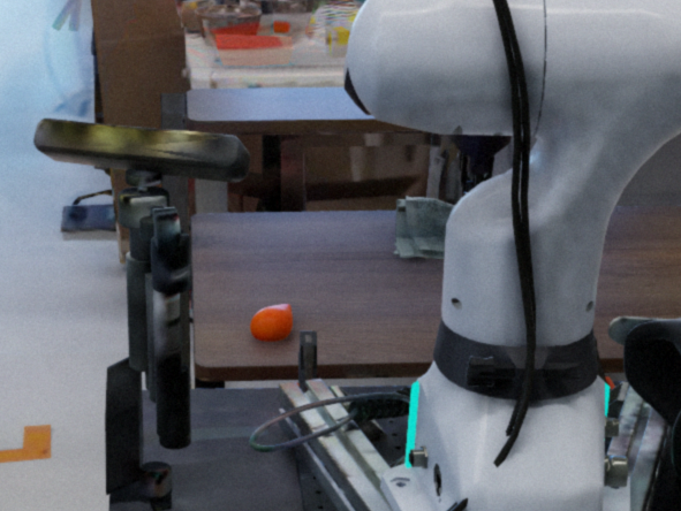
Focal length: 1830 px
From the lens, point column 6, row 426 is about 323cm away.
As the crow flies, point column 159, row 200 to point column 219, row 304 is 49cm.
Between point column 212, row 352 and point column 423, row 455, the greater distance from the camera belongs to point column 212, row 352.
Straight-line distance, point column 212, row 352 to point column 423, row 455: 50cm.
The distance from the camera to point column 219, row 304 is 191cm.
